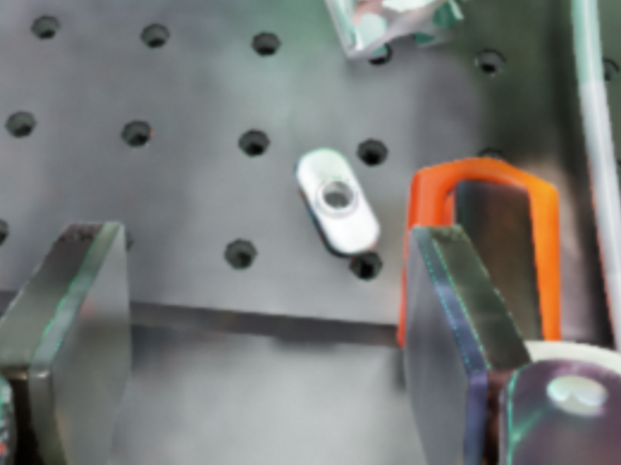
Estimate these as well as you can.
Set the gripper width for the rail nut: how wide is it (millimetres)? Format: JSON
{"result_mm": 12}
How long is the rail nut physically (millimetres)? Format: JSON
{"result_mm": 25}
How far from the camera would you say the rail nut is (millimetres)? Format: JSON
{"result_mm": 182}
